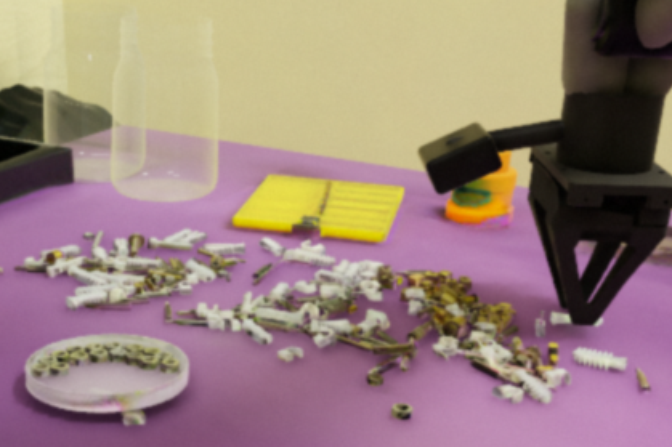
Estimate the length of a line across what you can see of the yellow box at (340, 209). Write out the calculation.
Actual size ~ 12.3 cm
Edge pixels: (245, 201), (395, 215)
Size in the image = sqrt((395 - 245)**2 + (215 - 201)**2) = 151 px
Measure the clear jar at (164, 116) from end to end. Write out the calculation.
Actual size ~ 16.6 cm
Edge pixels: (164, 14), (164, 201)
Size in the image = 201 - 14 = 187 px
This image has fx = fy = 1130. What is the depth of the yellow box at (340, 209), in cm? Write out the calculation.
Distance = focal length * actual size / size in the image = 1130 * 12.3 / 151 = 92.0 cm
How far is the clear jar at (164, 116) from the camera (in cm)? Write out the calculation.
Distance = focal length * actual size / size in the image = 1130 * 16.6 / 187 = 100.3 cm
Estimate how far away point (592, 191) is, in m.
0.645
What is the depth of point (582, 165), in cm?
66.9
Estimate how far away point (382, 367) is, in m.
0.654
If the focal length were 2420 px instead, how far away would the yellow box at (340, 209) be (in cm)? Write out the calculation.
Distance = focal length * actual size / size in the image = 2420 * 12.3 / 151 = 197.1 cm
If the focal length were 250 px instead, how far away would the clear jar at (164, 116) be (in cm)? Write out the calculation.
Distance = focal length * actual size / size in the image = 250 * 16.6 / 187 = 22.2 cm
